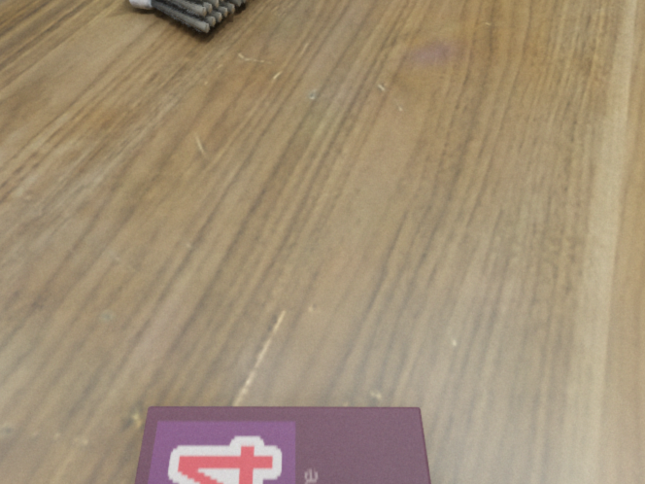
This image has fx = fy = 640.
What's the camera's distance to the spot at (47, 176)? Reply in plain English.
Around 10.4 inches.
Distance from camera: which is greater, the spot at (325, 245) or the spot at (435, 73)? Reply in plain English.
It would be the spot at (435, 73).
Depth estimate for the spot at (525, 272), please. Reply in plain English.
Around 9.5 inches.
I'd like the distance from the camera to the spot at (177, 38). Reply in plain English.
Approximately 13.3 inches.
